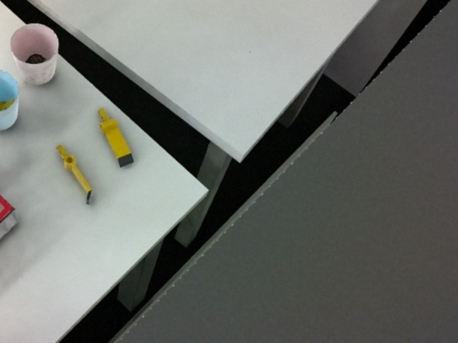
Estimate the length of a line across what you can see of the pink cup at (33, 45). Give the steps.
Real size ≈ 9.8 cm
Edge pixels: (25, 25), (49, 80)
Apparent size = √((49 - 25)² + (80 - 25)²) = 60 px
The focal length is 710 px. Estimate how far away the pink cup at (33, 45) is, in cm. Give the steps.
Depth = focal length × real size / apparent size = 710 × 9.8 / 60 = 116.0 cm
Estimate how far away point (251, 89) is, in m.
1.211
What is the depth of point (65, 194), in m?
1.117
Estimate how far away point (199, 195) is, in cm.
113.0
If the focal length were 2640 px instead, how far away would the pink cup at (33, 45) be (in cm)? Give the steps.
Depth = focal length × real size / apparent size = 2640 × 9.8 / 60 = 431.2 cm
